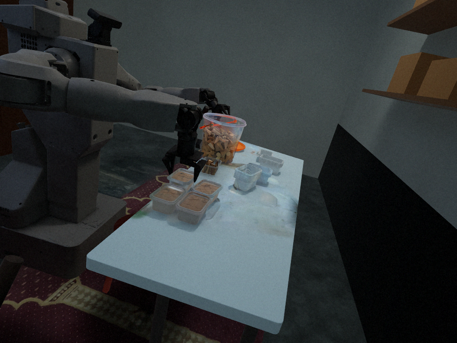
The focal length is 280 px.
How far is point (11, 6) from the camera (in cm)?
104.4
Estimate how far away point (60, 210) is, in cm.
138.2
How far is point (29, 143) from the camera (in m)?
1.330
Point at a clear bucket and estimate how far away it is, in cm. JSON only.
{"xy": [234, 131], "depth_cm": 121.1}
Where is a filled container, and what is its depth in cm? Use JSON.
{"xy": [189, 207], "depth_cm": 76.1}
